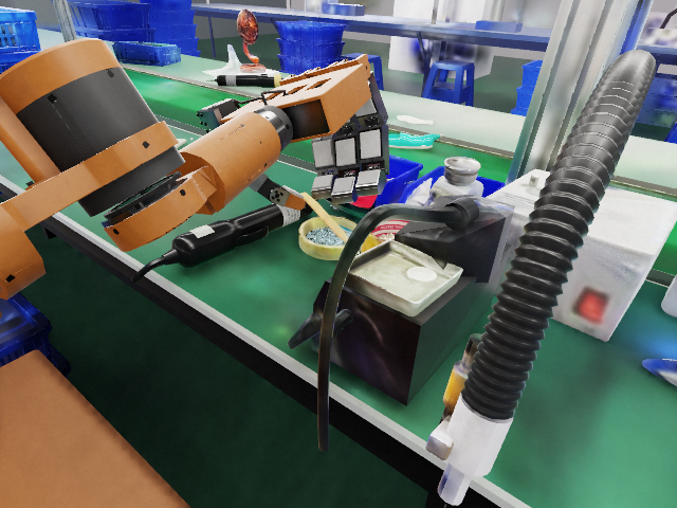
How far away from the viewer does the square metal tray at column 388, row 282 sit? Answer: 318 millimetres
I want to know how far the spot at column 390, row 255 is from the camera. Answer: 353 millimetres
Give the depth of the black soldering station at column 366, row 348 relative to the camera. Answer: 332 millimetres
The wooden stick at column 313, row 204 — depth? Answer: 532 millimetres
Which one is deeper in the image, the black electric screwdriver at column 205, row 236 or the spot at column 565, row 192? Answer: the black electric screwdriver at column 205, row 236
